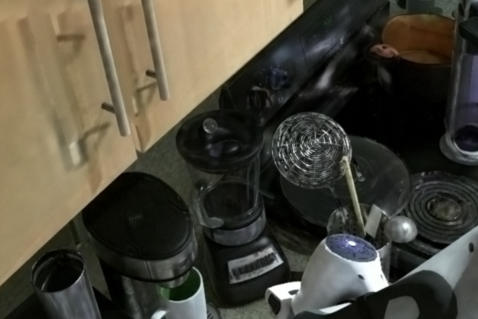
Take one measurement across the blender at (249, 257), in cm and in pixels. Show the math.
Real size ≈ 16.0 cm
Edge pixels: (207, 271), (281, 247)
Size in pixels = √((281 - 207)² + (271 - 247)²) = 78 px
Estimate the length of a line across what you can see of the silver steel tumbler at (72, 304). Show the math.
Real size ≈ 7.4 cm
Edge pixels: (47, 316), (94, 294)
Size in pixels = √((94 - 47)² + (316 - 294)²) = 52 px
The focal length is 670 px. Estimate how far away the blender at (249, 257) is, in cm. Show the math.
Depth = focal length × real size / size in pixels = 670 × 16.0 / 78 = 137.4 cm
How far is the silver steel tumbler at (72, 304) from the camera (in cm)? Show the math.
Depth = focal length × real size / size in pixels = 670 × 7.4 / 52 = 95.3 cm
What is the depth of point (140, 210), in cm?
114.9
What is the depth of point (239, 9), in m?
0.952
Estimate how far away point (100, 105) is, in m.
0.779
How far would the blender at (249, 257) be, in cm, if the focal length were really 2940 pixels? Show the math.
Depth = focal length × real size / size in pixels = 2940 × 16.0 / 78 = 603.1 cm
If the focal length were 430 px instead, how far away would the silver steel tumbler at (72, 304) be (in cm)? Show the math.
Depth = focal length × real size / size in pixels = 430 × 7.4 / 52 = 61.2 cm
